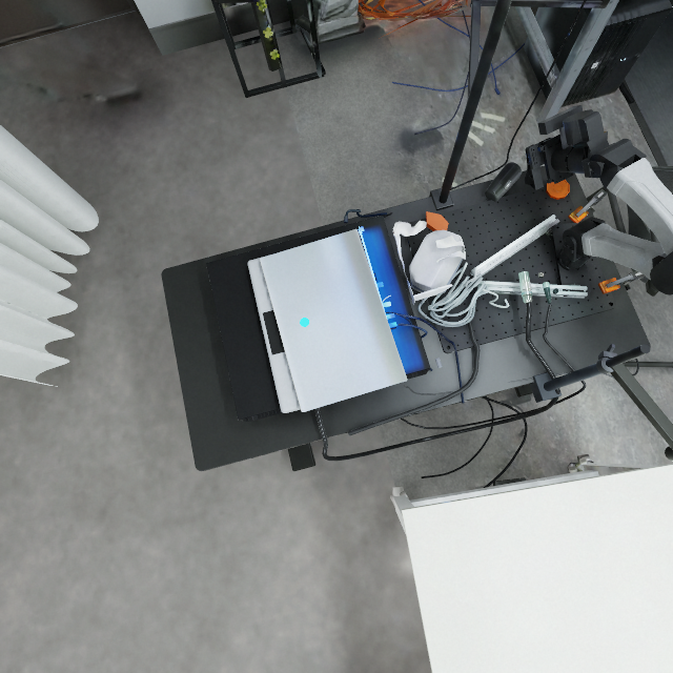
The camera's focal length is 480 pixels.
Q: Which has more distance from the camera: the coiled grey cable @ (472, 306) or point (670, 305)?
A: Point (670, 305).
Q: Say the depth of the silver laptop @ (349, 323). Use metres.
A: 1.14 m.
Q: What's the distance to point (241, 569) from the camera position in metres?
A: 1.85 m.
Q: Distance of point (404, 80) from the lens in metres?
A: 2.32 m.
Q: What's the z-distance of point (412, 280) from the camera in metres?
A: 1.23 m.
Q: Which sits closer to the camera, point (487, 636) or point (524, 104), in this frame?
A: Point (487, 636).
